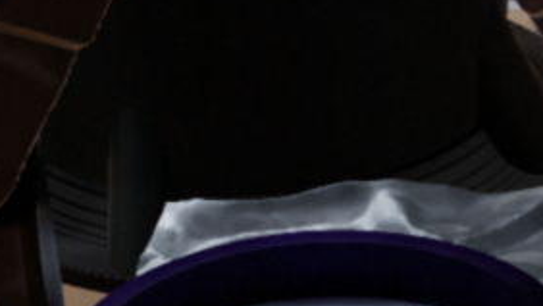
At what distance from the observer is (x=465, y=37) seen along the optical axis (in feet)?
1.297

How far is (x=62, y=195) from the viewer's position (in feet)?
1.310

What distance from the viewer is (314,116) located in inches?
15.15

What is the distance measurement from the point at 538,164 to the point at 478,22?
2.4 centimetres

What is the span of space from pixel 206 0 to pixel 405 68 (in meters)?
0.032

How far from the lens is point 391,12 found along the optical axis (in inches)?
15.07

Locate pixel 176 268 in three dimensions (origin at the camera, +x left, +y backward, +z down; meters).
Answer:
(0.012, -0.356, 0.015)

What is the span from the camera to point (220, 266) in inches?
14.29

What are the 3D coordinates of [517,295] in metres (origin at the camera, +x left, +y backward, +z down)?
(-0.032, -0.354, 0.018)

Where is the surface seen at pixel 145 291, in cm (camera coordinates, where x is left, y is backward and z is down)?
(1.7, -35.8, 1.8)

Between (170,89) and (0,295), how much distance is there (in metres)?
0.077

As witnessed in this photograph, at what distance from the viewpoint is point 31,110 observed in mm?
295

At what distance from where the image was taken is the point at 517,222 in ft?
1.284

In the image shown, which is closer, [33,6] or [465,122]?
[33,6]

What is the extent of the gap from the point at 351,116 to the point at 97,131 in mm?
37

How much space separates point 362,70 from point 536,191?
0.033 m

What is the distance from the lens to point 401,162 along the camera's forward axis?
394mm

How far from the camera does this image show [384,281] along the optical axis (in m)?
0.366
